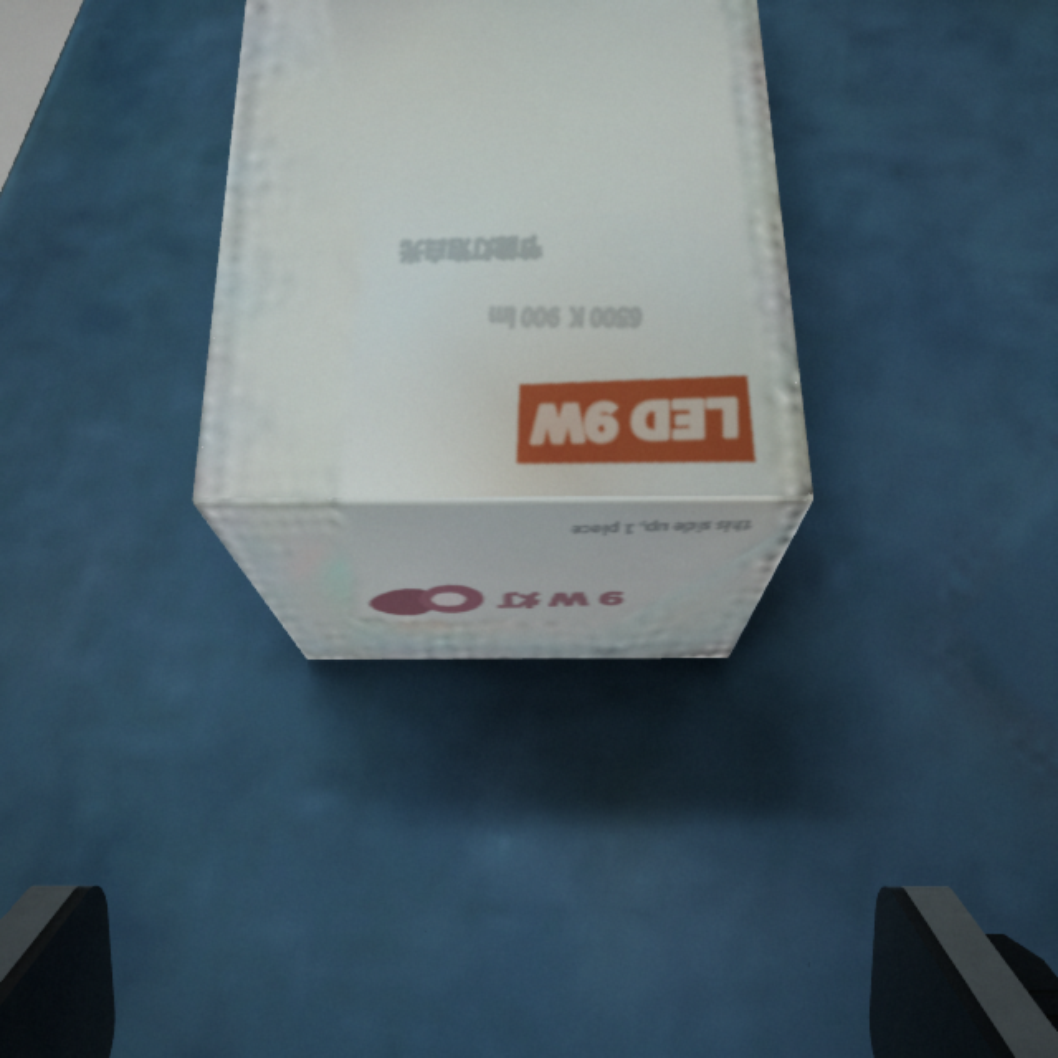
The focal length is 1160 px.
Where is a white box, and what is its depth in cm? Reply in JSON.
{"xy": [604, 309], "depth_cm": 20.6}
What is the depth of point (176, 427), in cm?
30.0
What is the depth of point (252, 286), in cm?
20.8
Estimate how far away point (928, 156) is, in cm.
33.1
